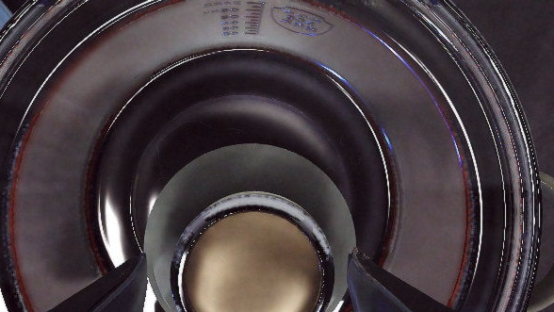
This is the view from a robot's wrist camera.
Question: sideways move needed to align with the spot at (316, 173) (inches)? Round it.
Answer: 1 in to the right

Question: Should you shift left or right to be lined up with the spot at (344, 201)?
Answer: Right

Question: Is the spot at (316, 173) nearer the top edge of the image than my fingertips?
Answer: Yes

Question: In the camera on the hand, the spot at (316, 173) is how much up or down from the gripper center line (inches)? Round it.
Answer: 1 in up

